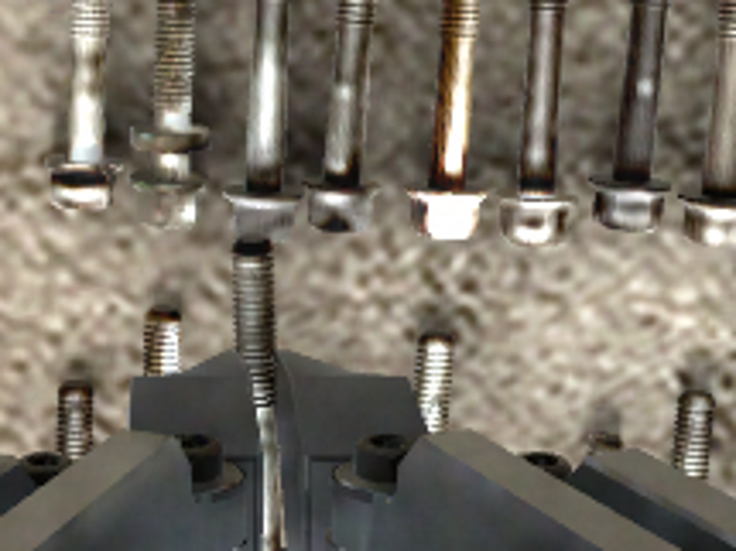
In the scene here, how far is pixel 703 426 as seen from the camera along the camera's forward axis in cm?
26.5

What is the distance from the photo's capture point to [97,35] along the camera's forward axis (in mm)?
244

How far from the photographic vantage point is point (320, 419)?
0.185m

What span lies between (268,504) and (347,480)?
0.070 m

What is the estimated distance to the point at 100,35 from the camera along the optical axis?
0.245 meters

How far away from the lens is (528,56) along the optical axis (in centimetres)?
25.1

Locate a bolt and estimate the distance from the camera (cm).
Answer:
(97, 186), 24.7 cm

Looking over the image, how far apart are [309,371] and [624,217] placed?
0.210 ft

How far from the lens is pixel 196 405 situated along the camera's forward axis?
188mm

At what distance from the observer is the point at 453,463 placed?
0.495 feet

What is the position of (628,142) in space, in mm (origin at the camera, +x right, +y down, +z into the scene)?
(34, -17, 252)

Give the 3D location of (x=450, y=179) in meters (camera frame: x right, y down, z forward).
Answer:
(0.011, -0.013, 0.251)

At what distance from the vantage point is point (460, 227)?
25.2cm
